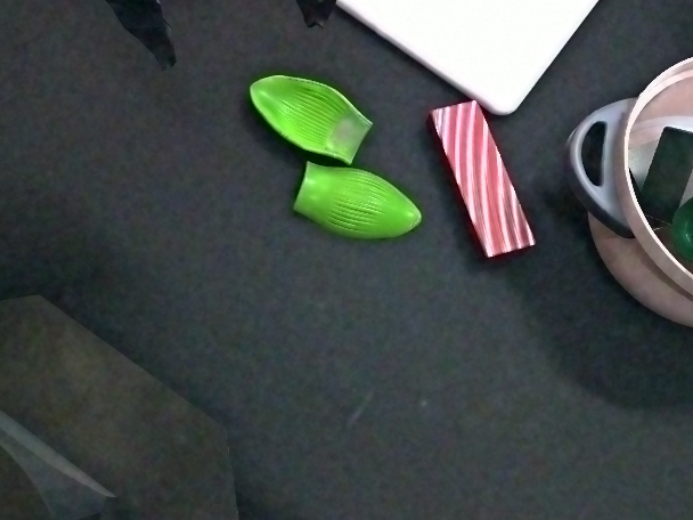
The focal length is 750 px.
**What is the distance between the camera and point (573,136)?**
315 mm

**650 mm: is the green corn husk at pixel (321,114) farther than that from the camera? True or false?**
False

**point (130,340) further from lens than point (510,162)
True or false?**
False

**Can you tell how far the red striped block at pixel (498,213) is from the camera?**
342 mm

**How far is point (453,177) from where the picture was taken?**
347 mm

